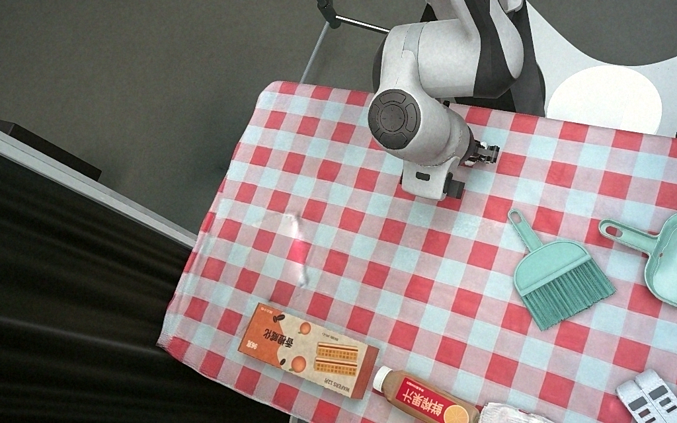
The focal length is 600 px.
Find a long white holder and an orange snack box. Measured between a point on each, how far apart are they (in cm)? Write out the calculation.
Long white holder: at (648, 383), depth ≈ 80.3 cm
Orange snack box: at (344, 353), depth ≈ 94.3 cm
Offset across the image ≈ 40.6 cm
Depth offset = 94.3 − 80.3 = 14.0 cm
Total distance = √(offset across the image² + depth offset²) = √(40.6² + 14.0²) = 42.9 cm
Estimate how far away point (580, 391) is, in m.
0.846
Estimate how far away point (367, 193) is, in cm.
108.7
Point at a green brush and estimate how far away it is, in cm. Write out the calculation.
Location: (568, 291)
Opposite edges: (516, 208), (579, 311)
Span in pixels = √((579 − 516)² + (311 − 208)²) = 121 px
Actual span ≈ 18.6 cm
Depth = focal length × actual span / span in pixels = 600 × 18.6 / 121 = 92.2 cm
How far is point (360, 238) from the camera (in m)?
1.057
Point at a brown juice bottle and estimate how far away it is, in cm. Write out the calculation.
Location: (406, 396)
Opposite edges: (421, 420), (437, 387)
Span in pixels = √((437 − 421)² + (420 − 387)²) = 37 px
Actual span ≈ 5.3 cm
Depth = focal length × actual span / span in pixels = 600 × 5.3 / 37 = 85.9 cm
